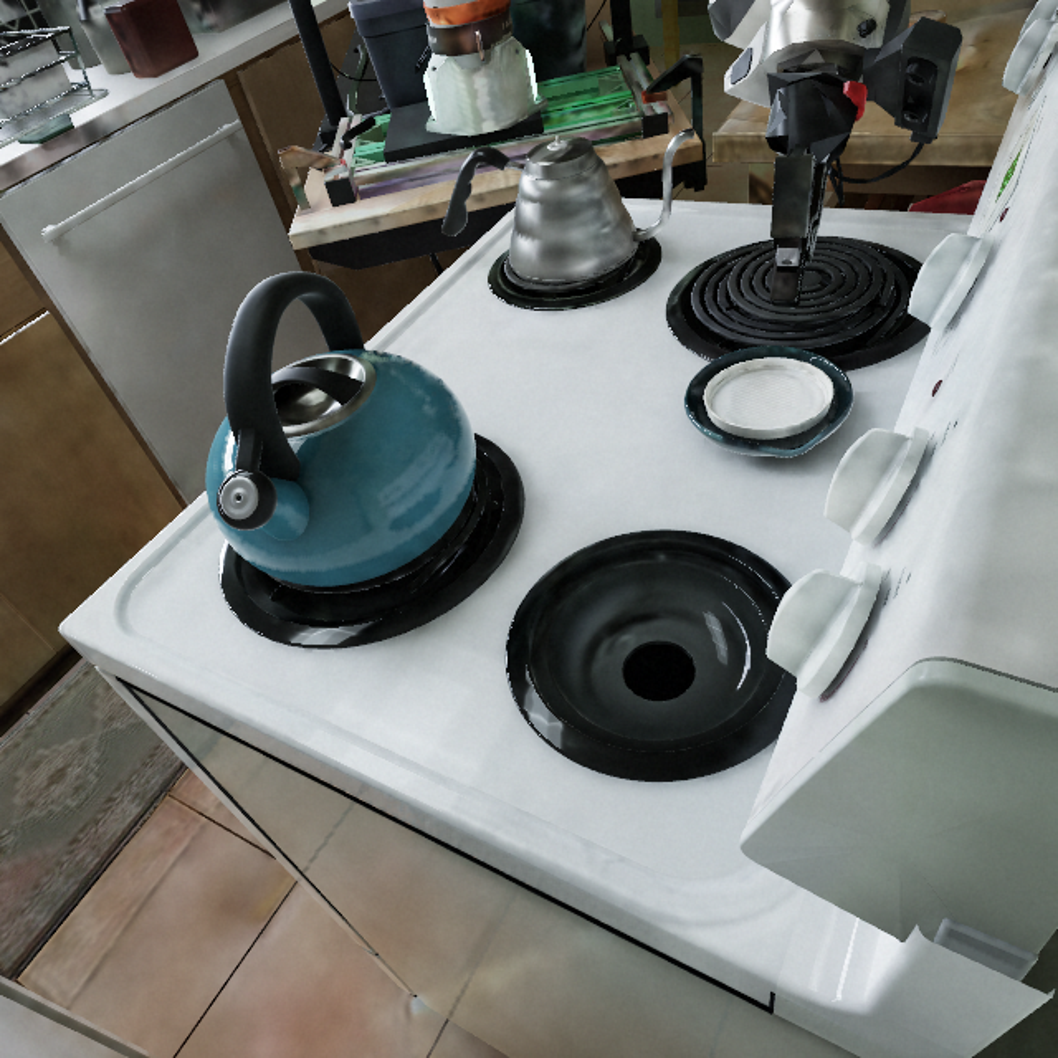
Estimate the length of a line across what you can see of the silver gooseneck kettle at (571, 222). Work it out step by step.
True size ~ 11.1 cm
Edges: (566, 162), (576, 280)
Apparent size = sqrt((576 - 566)**2 + (280 - 162)**2) = 118 px
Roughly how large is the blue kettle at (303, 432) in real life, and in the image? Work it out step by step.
True size ~ 17.7 cm
Edges: (224, 362), (430, 546)
Apparent size = sqrt((430 - 224)**2 + (546 - 362)**2) = 276 px
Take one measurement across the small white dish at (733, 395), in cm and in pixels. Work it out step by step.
True size ~ 9.5 cm
Edges: (704, 399), (831, 399)
Apparent size = 831 - 704 = 127 px
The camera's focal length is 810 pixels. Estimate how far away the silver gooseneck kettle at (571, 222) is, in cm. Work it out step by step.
Distance = focal length * true size / apparent size = 810 * 11.1 / 118 = 76.2 cm
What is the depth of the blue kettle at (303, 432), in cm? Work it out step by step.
Distance = focal length * true size / apparent size = 810 * 17.7 / 276 = 51.9 cm
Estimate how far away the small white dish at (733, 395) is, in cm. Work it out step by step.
Distance = focal length * true size / apparent size = 810 * 9.5 / 127 = 60.6 cm
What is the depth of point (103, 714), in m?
1.69
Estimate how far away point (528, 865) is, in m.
0.42
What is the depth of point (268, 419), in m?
0.48
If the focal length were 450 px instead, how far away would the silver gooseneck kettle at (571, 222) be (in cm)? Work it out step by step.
Distance = focal length * true size / apparent size = 450 * 11.1 / 118 = 42.3 cm
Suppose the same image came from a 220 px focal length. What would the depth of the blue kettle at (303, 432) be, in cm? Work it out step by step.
Distance = focal length * true size / apparent size = 220 * 17.7 / 276 = 14.1 cm
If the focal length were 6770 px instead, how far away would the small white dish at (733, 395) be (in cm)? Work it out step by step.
Distance = focal length * true size / apparent size = 6770 * 9.5 / 127 = 506.4 cm
